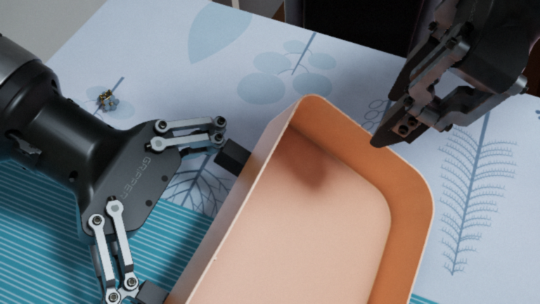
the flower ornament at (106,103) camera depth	48.8 centimetres
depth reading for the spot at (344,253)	38.5 centimetres
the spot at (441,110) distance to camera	28.2 centimetres
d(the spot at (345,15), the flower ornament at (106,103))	35.7 centimetres
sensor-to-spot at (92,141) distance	32.2 centimetres
